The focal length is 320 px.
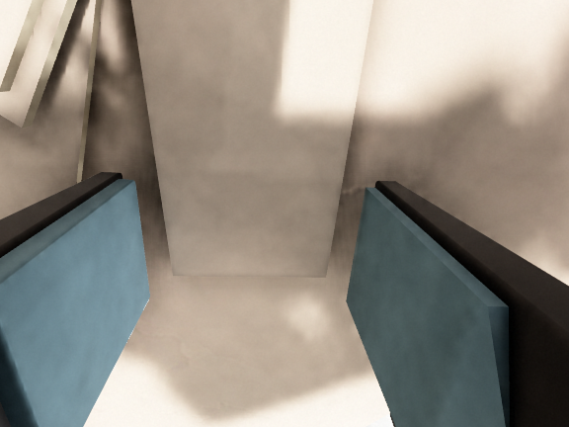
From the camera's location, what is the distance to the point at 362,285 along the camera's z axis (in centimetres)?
6.6

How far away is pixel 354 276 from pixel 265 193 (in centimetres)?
2.7

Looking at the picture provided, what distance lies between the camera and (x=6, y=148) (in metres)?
0.06

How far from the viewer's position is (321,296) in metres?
0.09

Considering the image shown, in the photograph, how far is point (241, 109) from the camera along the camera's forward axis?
56 mm

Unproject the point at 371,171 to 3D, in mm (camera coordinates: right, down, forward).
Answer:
(18, -9, 71)

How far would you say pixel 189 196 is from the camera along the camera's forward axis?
0.208ft

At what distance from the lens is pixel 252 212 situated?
0.218ft

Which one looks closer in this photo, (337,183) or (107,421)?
(337,183)

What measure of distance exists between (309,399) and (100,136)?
10.5 centimetres

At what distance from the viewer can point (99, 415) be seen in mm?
107

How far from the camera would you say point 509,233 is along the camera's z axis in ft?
0.27

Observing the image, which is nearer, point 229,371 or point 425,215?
point 425,215

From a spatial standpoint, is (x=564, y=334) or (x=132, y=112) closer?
(x=564, y=334)

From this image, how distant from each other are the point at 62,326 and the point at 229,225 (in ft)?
0.12

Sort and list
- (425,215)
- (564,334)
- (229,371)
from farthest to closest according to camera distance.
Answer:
(229,371)
(425,215)
(564,334)

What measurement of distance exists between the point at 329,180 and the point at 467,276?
33mm

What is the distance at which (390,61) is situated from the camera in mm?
61

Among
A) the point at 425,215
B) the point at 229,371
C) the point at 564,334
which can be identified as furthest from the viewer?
the point at 229,371

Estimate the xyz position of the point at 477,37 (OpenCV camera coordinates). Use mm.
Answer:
(33, -30, 60)

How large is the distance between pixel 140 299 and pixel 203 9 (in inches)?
2.17

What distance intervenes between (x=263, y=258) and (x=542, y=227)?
0.07 meters

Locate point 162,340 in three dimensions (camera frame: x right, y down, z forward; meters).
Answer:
(-0.036, 0.038, 0.091)
